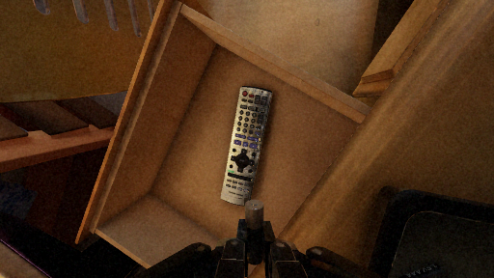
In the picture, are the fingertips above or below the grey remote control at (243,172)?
below

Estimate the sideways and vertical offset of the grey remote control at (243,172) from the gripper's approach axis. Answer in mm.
11 mm to the left; 26 mm up

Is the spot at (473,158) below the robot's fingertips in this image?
no

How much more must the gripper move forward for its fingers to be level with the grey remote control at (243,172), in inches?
approximately 6.5 in

